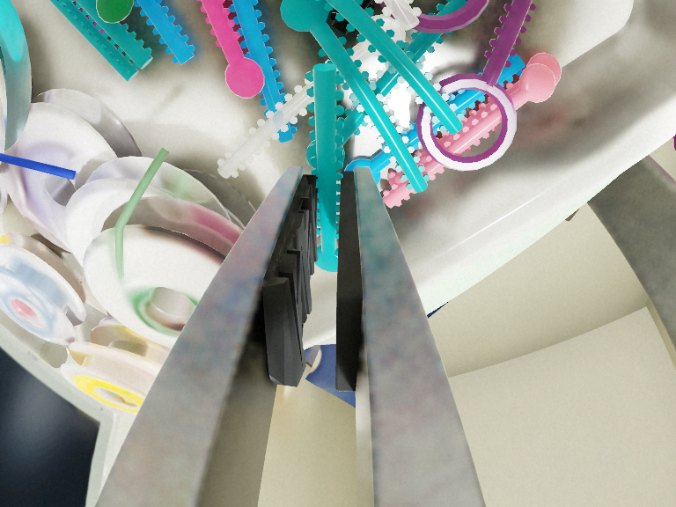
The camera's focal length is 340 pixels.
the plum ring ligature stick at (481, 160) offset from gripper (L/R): Right 41 millimetres
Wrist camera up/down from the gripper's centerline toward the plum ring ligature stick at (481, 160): Up
